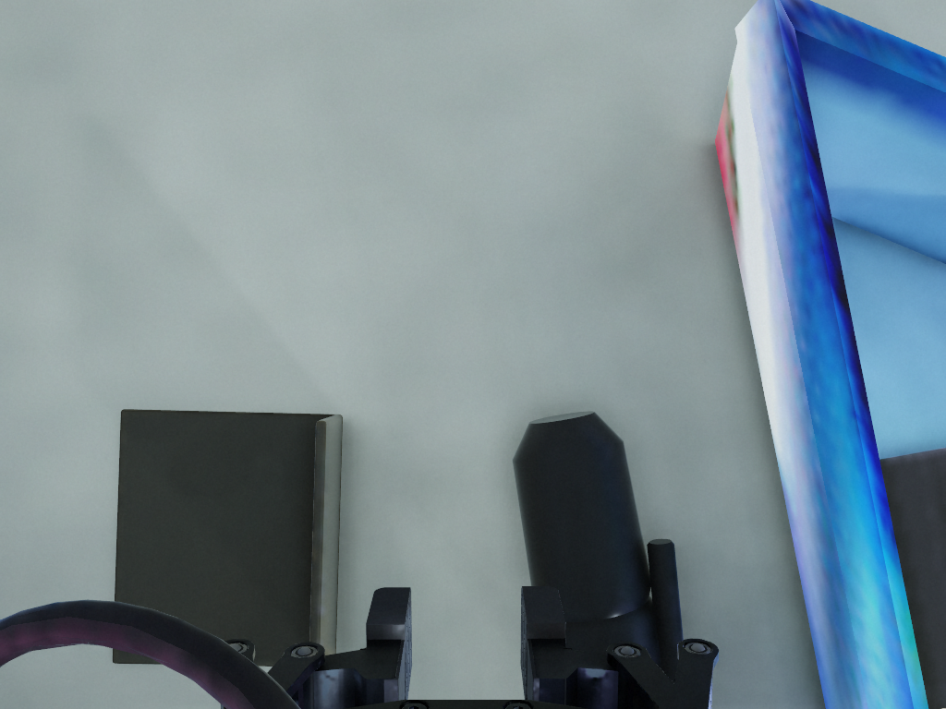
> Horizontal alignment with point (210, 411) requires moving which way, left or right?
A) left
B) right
A) left
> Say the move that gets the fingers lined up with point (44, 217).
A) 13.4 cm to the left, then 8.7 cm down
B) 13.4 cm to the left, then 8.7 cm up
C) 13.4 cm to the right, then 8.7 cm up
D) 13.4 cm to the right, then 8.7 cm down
B) 13.4 cm to the left, then 8.7 cm up
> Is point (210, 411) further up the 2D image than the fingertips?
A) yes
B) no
A) yes
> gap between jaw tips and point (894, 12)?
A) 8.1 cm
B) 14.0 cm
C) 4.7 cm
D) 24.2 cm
D) 24.2 cm
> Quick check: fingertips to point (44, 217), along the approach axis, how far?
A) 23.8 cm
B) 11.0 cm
B) 11.0 cm
